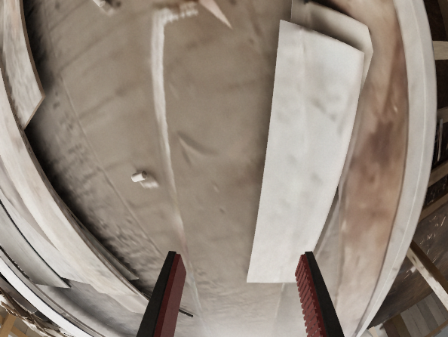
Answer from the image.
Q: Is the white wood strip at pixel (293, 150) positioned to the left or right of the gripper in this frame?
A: Right
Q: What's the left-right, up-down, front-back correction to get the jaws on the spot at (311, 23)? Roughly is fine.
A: 4 centimeters right; 14 centimeters up; 2 centimeters forward
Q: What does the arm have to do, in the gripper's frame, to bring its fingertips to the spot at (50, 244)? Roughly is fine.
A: 22 centimeters left; 4 centimeters down; 1 centimeter forward
